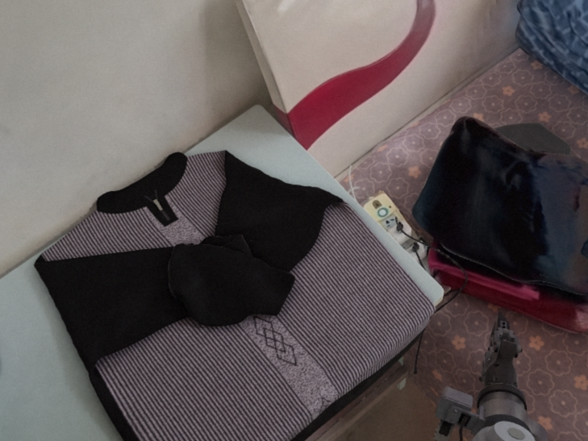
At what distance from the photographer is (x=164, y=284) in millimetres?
1056

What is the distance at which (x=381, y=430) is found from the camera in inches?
62.57

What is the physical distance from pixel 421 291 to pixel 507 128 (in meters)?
0.481

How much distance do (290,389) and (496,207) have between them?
0.504 m

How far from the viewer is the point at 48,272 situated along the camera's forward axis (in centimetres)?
109.2

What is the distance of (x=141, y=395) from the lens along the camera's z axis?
0.986 metres

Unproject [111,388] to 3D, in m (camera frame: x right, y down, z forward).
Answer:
(-0.271, 0.250, 0.995)

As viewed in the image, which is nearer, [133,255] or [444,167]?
[133,255]

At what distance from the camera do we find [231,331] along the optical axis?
1.017 m

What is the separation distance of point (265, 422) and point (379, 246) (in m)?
0.323

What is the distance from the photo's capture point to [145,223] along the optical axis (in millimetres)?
1123

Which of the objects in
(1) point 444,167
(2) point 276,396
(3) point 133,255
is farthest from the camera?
(1) point 444,167

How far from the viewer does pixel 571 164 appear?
120.4 cm

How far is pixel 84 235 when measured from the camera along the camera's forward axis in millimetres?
1128

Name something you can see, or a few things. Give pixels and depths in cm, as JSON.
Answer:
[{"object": "dark folded cloth", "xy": [480, 198], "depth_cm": 118.2}, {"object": "black grey sweater", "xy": [247, 368], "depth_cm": 98.8}]

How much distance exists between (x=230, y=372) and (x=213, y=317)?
0.091m

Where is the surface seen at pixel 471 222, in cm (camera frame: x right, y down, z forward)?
(31.9, 0.4, 116.3)

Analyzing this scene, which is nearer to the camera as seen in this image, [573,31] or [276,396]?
[276,396]
